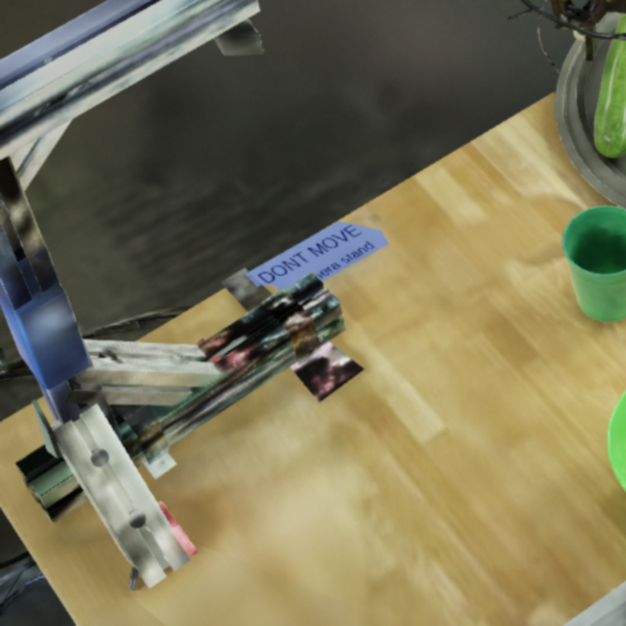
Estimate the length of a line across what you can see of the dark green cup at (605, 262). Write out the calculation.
Physical size ≈ 10.2 cm
Opposite edges: (605, 206), (605, 322)
Apparent size = 322 − 206 = 116 px
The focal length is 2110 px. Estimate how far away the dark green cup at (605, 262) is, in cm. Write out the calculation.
Distance = focal length × physical size / apparent size = 2110 × 10.2 / 116 = 185.5 cm
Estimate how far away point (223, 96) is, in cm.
306.5
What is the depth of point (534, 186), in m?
1.945
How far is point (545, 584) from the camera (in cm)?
168.4
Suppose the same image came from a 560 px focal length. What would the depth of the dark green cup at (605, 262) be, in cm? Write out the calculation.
Distance = focal length × physical size / apparent size = 560 × 10.2 / 116 = 49.2 cm
